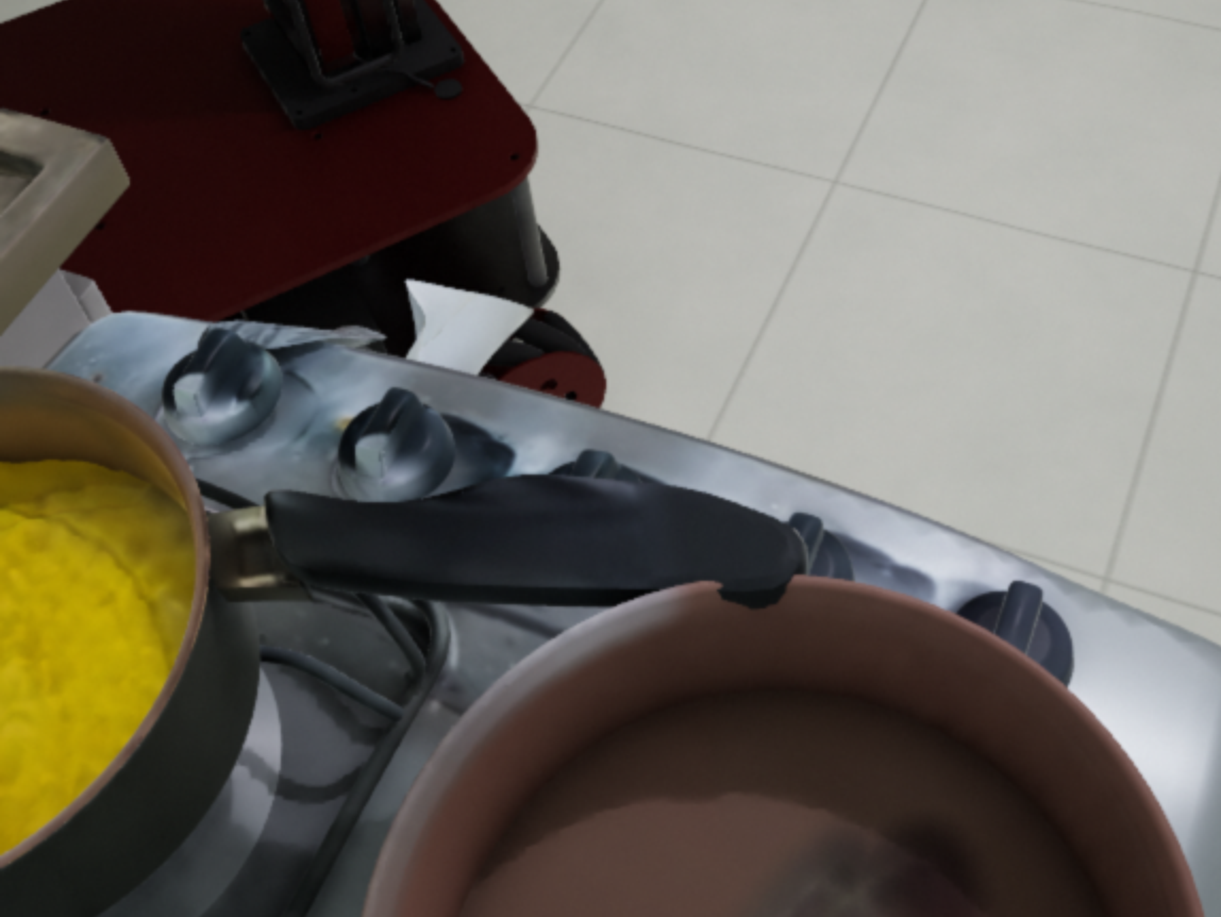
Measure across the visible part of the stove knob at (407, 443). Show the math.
Real size ≈ 4.5 cm
Opposite edges: (347, 491), (440, 417)
Apparent size = √((440 - 347)² + (491 - 417)²) = 119 px
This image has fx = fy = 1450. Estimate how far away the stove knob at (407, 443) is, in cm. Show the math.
Depth = focal length · real size / apparent size = 1450 · 4.5 / 119 = 54.8 cm
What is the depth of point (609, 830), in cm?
41.3
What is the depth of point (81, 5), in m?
1.603
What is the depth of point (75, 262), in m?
1.377
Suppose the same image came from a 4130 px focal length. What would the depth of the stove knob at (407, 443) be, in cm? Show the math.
Depth = focal length · real size / apparent size = 4130 · 4.5 / 119 = 156.2 cm
